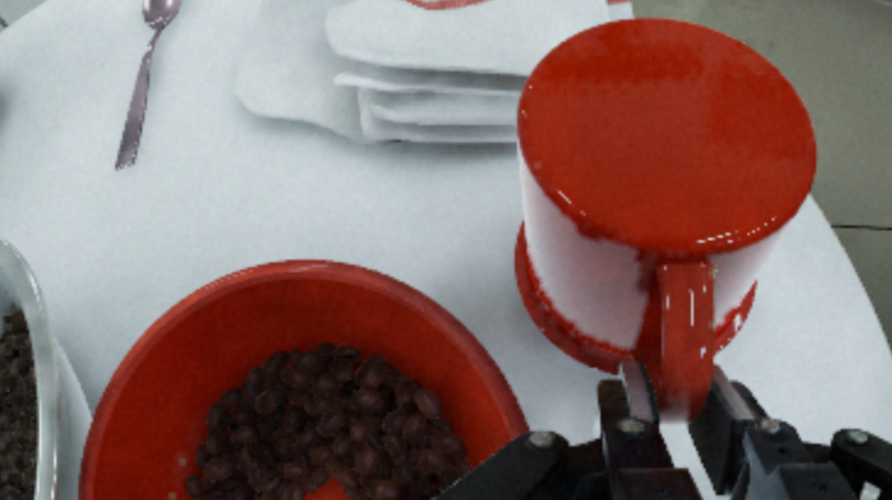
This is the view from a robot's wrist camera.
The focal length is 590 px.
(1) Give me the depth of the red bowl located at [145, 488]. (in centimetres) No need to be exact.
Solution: Approximately 18 cm.
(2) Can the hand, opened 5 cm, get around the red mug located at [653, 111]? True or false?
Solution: False.
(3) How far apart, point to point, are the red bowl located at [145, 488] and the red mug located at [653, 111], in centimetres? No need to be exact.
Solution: Approximately 21 cm.
